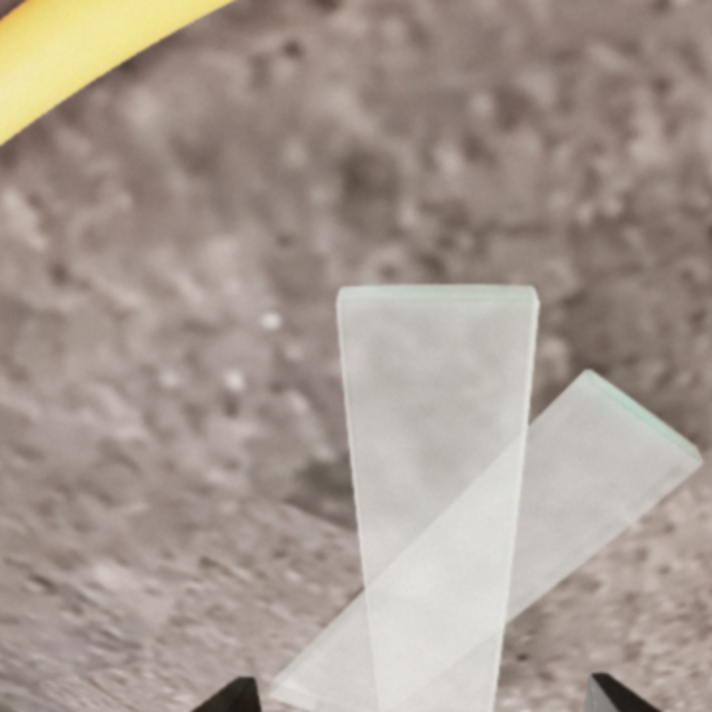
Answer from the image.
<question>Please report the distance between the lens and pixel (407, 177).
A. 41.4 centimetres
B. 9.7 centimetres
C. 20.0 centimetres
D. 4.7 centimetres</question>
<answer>B</answer>
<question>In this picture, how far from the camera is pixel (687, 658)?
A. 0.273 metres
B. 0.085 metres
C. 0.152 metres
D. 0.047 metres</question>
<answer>C</answer>
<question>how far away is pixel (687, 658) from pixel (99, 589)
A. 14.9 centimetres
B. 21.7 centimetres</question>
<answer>A</answer>
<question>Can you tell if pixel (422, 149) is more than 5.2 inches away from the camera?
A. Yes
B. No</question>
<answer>B</answer>
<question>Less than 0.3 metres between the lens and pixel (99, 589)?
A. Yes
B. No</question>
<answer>A</answer>
